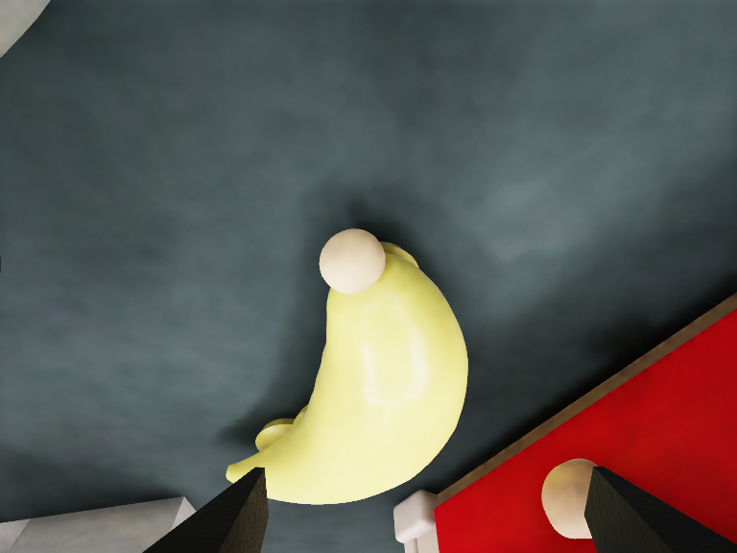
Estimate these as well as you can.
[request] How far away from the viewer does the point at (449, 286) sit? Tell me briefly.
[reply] Maybe 139 millimeters.
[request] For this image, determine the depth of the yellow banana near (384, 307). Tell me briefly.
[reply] 115 millimeters or so.
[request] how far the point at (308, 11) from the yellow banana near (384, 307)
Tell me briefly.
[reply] Roughly 53 millimeters in a straight line.
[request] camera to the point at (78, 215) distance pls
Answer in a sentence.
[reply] That's 122 millimeters.
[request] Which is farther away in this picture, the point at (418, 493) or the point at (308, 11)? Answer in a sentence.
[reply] The point at (418, 493) is the more distant one.
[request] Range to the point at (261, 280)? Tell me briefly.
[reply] Roughly 136 millimeters.
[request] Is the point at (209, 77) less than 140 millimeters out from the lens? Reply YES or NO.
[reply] YES
